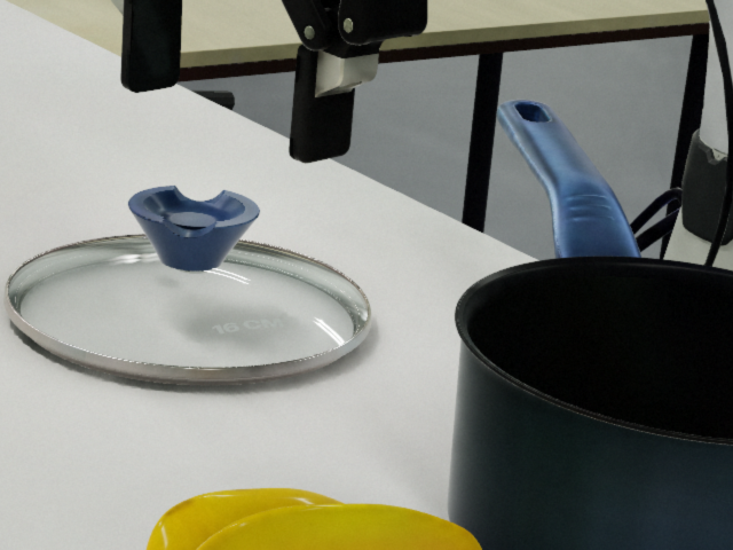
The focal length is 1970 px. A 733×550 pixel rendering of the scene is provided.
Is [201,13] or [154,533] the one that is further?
[201,13]

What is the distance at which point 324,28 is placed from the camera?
24.18 inches

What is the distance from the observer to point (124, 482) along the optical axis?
77.0cm

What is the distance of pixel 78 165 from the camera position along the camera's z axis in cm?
113.5

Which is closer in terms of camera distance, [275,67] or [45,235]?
[45,235]

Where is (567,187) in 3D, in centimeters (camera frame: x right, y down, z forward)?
(8.7, -3.8, 85.6)

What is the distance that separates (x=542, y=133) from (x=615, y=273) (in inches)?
4.91

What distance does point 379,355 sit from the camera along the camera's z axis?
913 mm

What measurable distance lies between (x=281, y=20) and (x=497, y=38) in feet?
0.682

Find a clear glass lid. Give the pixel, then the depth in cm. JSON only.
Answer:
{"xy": [220, 319], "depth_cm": 88.1}

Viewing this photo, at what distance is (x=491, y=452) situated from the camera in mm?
703

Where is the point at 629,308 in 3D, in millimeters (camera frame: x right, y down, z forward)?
(108, 14, 814)

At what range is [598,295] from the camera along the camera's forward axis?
809mm

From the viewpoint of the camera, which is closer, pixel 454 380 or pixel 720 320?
pixel 720 320

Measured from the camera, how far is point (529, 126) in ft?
3.021

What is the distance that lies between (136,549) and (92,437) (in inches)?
3.72

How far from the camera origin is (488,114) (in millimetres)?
2326

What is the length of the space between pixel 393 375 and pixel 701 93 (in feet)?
4.030
